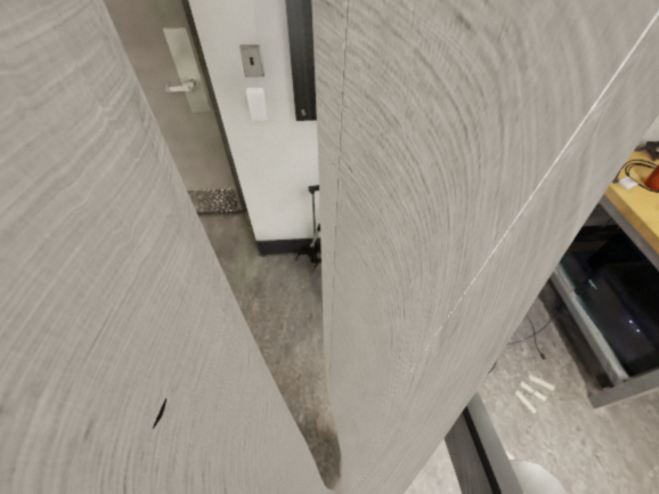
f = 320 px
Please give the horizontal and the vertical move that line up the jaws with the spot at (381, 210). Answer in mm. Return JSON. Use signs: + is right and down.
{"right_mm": 26, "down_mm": -40}
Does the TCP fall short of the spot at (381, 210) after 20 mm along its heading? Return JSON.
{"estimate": true}
